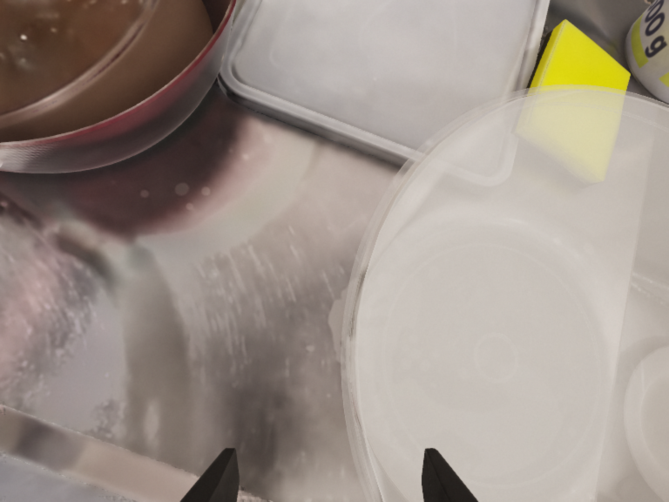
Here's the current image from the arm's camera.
Query: What is the up/down distance the TCP must travel in the tool frame to align with the spot at pixel column 263, row 490? Reply in plain English.
Result: A correction of 5.0 inches down.
Query: what correction lines the end effector up with the spot at pixel column 369, row 197? horizontal and vertical
Reply in plain English.
Result: Roughly 1.1 inches to the right and 0.7 inches up.
Query: How far off is the spot at pixel column 269, row 175 from whoever took this picture? Reply in plain English.
Result: Somewhere near 11.9 inches.
Query: Does the hand have to go higher or lower in its camera image to point at the spot at pixel column 269, row 175? Reply in plain English.
Result: I'd say up.
Query: How far away from the viewer does the spot at pixel column 263, row 490 sit? Reply in plain English.
Result: Around 10.0 inches.
